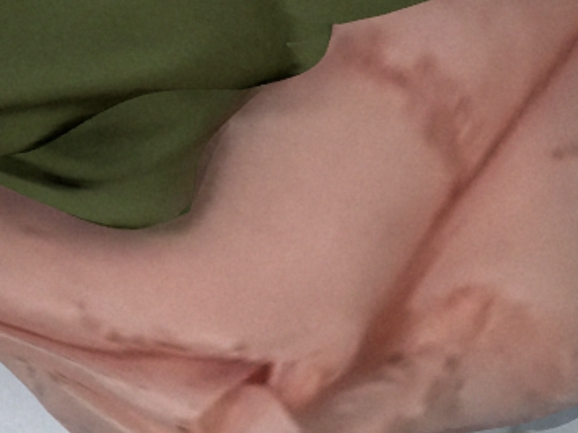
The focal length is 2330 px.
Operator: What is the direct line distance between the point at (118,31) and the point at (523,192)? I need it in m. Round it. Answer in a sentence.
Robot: The distance of the point at (118,31) from the point at (523,192) is about 0.11 m.
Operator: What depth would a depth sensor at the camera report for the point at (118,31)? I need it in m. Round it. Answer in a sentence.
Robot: In this image, the depth of the point at (118,31) is roughly 0.26 m.
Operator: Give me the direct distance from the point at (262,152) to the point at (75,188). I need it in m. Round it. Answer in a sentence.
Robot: The segment joining the point at (262,152) and the point at (75,188) has a length of 0.03 m.
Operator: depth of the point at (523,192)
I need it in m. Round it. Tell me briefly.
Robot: The depth of the point at (523,192) is 0.36 m.
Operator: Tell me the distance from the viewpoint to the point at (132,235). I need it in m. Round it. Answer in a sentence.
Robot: Seen from the camera, the point at (132,235) lies at a depth of 0.33 m.
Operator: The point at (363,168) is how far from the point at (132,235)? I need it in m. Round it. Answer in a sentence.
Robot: The 3D distance between the point at (132,235) and the point at (363,168) comes to 0.03 m.
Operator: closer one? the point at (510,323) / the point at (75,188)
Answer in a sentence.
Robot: The point at (510,323) and the point at (75,188) differ in depth, and the closer of them is the point at (75,188).
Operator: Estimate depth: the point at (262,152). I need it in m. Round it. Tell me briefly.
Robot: The point at (262,152) is at a depth of 0.33 m.
